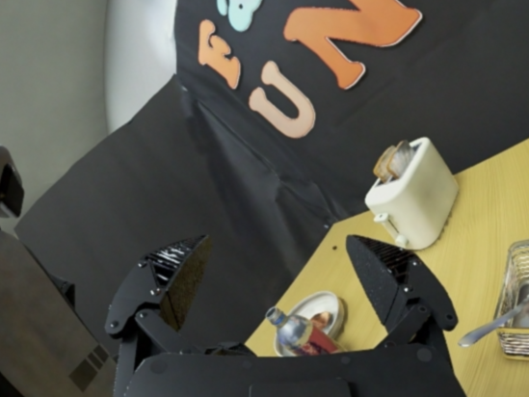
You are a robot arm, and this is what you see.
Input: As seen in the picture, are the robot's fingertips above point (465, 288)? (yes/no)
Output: Yes.
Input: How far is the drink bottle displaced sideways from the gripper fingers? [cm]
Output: It comes to 6.4 centimetres right.
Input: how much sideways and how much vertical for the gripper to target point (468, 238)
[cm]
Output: Adjust 38.7 centimetres right and 10.9 centimetres down.
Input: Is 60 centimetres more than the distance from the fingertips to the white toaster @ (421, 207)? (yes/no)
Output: Yes
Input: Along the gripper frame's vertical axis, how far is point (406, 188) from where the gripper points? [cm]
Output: Move the gripper 3.7 centimetres down.
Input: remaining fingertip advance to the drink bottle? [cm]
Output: The drink bottle is 8.8 centimetres ahead.
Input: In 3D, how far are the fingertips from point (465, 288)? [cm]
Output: Distance is 36.1 centimetres.
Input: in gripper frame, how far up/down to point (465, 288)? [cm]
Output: Move the gripper 15.5 centimetres down.
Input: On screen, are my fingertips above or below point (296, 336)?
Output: In the picture, the fingertips are above point (296, 336).
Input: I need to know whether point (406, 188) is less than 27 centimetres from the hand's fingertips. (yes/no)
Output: No
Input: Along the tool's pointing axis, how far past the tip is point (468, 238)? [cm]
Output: I'd say 14.6 centimetres.
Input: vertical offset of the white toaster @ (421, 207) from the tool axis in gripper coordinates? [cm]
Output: Shift 7.5 centimetres down.
